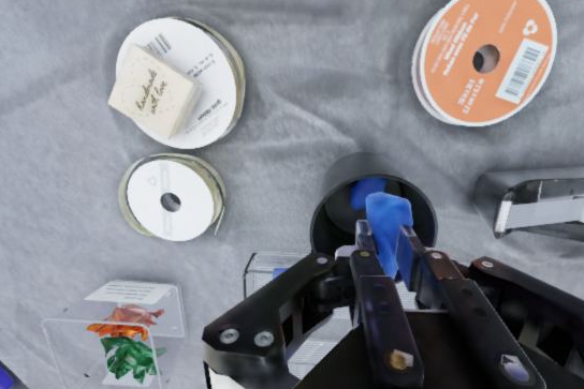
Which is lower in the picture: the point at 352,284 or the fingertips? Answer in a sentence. The point at 352,284 is lower in the picture.
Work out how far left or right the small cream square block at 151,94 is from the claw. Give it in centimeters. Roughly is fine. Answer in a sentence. In the left-right direction, the small cream square block at 151,94 is displaced from the claw by 17 cm to the left.
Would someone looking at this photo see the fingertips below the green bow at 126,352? No.
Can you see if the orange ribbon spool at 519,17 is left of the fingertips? No
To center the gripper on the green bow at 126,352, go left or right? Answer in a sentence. In the photo, the green bow at 126,352 is found to the left of the gripper.
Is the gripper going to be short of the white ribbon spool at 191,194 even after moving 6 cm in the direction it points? Yes
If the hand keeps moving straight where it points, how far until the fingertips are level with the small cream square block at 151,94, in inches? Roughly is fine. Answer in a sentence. In the gripper's forward direction, the gap from the tips to the small cream square block at 151,94 measures 3 in.
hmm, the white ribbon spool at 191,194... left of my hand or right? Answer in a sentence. Compared with the jaws, the white ribbon spool at 191,194 is off to the left.
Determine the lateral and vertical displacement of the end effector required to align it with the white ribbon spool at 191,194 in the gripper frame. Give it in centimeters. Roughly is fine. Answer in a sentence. Aligning the claw with the white ribbon spool at 191,194 in the gripper frame takes 16 cm to the left and 1 cm down.
